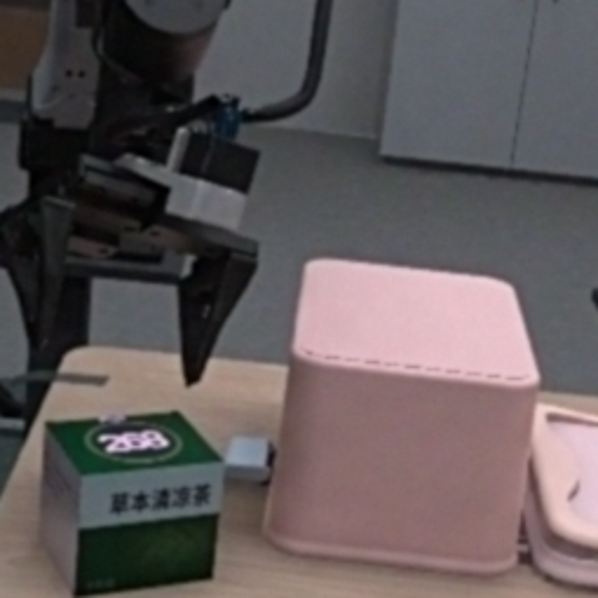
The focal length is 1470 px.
Between the square box @ [118, 512] and the point at [167, 254], the greater distance from the camera belongs to the point at [167, 254].
The nearer to the camera, of the point at [467, 343] and the point at [97, 399], is the point at [467, 343].
Going straight from the point at [167, 254] to the square box @ [118, 512] covers 24 inches.
Taking depth into account, the point at [592, 580] and the point at [97, 399] are 15 inches apart.
